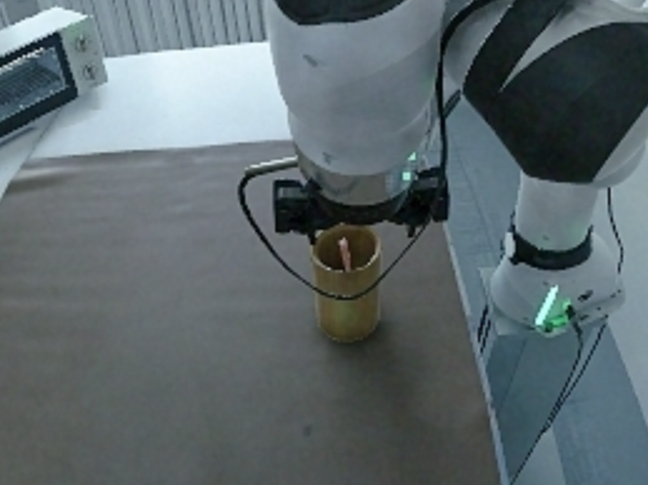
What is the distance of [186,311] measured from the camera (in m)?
0.75

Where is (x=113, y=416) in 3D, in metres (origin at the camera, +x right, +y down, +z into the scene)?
(-0.244, 0.218, 0.626)

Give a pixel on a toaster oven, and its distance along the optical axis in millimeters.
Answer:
(26, 51), 1054 millimeters

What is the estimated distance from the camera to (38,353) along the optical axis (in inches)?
27.26

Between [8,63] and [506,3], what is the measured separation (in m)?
1.14

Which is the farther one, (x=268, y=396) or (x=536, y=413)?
(x=536, y=413)

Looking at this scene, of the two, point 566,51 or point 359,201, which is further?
point 359,201

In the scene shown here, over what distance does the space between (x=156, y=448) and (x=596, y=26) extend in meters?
0.59

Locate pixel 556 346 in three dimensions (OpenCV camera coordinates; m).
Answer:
(0.381, 0.180, 0.867)

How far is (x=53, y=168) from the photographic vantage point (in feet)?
3.36

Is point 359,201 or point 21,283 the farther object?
point 21,283

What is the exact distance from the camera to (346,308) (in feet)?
2.13

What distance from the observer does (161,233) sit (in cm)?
86.7

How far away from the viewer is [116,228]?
88.1 cm

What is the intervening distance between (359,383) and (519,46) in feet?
1.60

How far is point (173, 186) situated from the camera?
958 mm

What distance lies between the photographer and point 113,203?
93.0 centimetres

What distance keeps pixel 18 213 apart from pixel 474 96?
905mm
